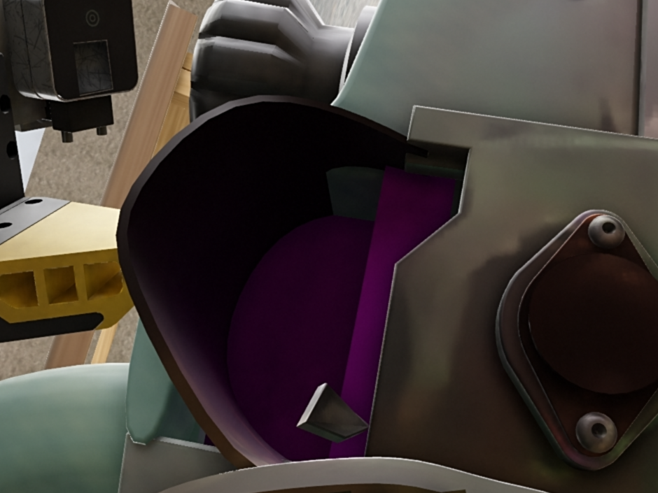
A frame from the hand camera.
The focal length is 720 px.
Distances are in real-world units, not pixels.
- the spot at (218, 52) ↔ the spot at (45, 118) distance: 15 cm.
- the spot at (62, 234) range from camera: 22 cm.
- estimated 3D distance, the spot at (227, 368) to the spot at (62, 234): 10 cm.
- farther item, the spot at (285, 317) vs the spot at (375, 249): The spot at (285, 317).
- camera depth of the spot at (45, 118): 30 cm.
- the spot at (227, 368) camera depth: 15 cm.
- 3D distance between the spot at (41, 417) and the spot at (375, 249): 8 cm.
